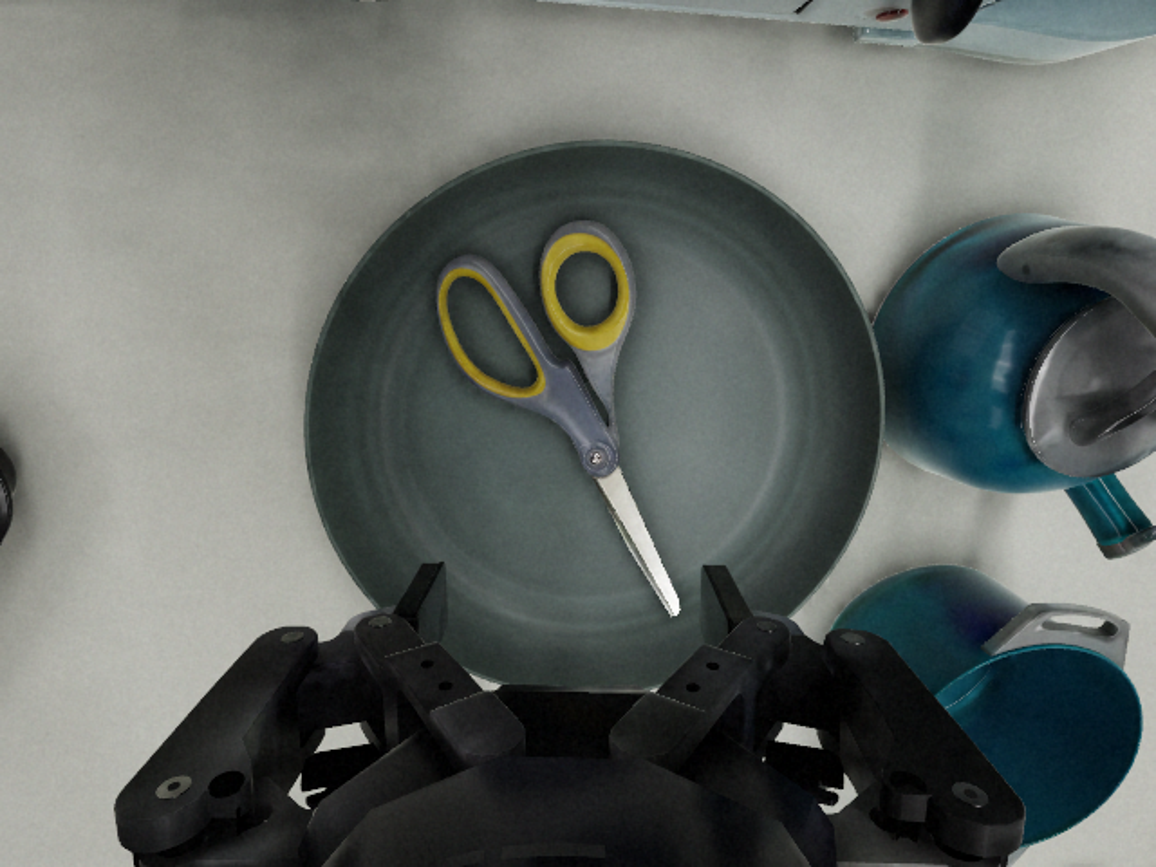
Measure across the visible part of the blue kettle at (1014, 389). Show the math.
Real span ≈ 12.1 cm
Endpoints: (1014, 213), (1014, 493)
Apparent span = 493 − 213 = 280 px
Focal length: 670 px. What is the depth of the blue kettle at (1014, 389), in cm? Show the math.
Distance from the camera = focal length × real span ÷ apparent span = 670 × 12.1 ÷ 280 = 29.0 cm
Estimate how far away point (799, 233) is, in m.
0.271
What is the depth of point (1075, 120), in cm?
29.3
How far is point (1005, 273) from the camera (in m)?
0.263
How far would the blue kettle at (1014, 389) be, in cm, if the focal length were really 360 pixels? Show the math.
Distance from the camera = focal length × real span ÷ apparent span = 360 × 12.1 ÷ 280 = 15.6 cm
